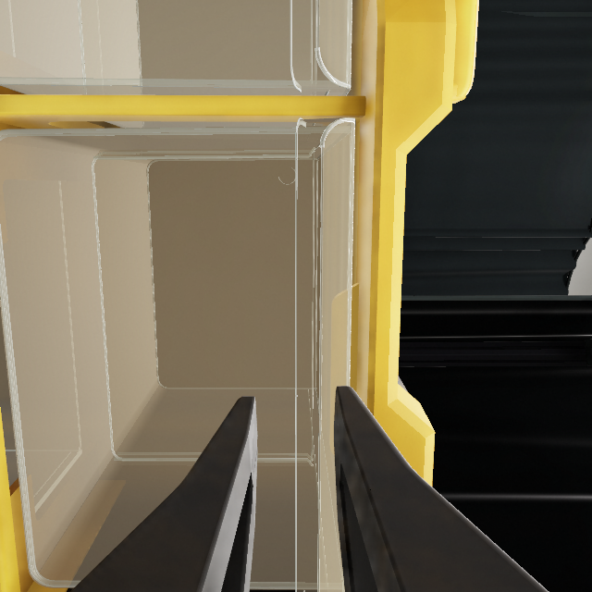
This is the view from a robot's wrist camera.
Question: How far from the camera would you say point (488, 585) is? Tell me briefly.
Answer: Looking through the camera, point (488, 585) is about 5.5 cm away.

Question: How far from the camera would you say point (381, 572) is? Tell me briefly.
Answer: Looking through the camera, point (381, 572) is about 6.5 cm away.

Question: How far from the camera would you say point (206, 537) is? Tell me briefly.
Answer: Looking through the camera, point (206, 537) is about 6.7 cm away.

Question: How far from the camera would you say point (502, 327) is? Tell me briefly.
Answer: Looking through the camera, point (502, 327) is about 161.6 cm away.

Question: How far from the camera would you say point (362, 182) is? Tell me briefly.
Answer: Looking through the camera, point (362, 182) is about 12.0 cm away.

